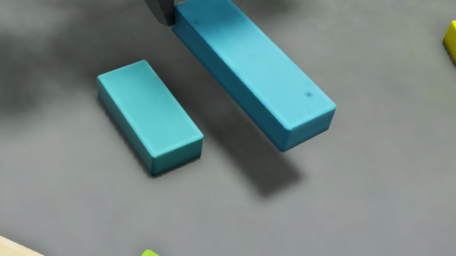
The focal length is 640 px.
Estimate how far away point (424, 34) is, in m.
0.376
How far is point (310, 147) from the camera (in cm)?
31.0
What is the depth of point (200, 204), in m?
0.281
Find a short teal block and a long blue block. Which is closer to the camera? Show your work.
Short teal block: pixel (160, 118), depth ≈ 29.0 cm
Long blue block: pixel (282, 116), depth ≈ 25.2 cm
Comparison: 25.2 < 29.0
Answer: long blue block
